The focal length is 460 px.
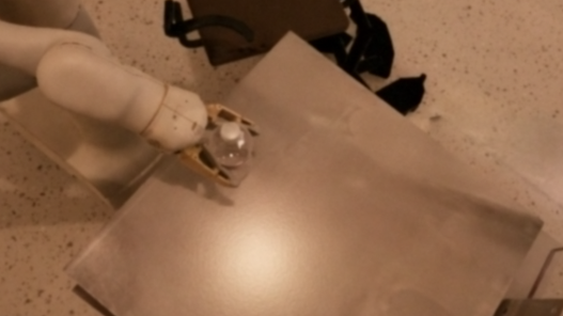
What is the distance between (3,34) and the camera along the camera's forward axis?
1.854 ft

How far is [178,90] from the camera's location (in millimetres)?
639

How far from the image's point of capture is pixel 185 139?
0.638 metres

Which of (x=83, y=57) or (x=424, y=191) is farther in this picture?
(x=424, y=191)

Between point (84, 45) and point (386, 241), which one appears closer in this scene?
point (84, 45)

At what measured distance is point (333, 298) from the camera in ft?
2.524

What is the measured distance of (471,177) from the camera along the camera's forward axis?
861 millimetres

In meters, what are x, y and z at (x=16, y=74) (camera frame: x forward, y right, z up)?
(0.877, -0.494, 0.157)

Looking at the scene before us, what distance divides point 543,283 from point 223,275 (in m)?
0.623

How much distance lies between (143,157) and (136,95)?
0.890 m

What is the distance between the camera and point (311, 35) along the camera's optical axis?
134.3 cm

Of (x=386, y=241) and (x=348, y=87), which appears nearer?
(x=386, y=241)

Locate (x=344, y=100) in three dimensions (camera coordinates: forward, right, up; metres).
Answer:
(0.883, 0.123, 0.112)

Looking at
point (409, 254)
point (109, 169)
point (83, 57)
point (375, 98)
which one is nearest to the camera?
point (83, 57)

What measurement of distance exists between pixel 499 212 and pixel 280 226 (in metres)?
0.417

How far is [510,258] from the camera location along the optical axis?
81.9 centimetres

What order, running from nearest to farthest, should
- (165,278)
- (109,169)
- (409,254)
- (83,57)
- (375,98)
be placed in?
(83,57)
(165,278)
(409,254)
(375,98)
(109,169)

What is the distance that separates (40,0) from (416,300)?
31.48 inches

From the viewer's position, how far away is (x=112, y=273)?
2.458 feet

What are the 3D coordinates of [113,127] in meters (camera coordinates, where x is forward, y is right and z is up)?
(1.236, -0.444, 0.081)

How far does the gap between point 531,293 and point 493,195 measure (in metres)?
0.184

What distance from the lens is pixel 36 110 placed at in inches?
55.26

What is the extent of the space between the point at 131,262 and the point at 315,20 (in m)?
0.894
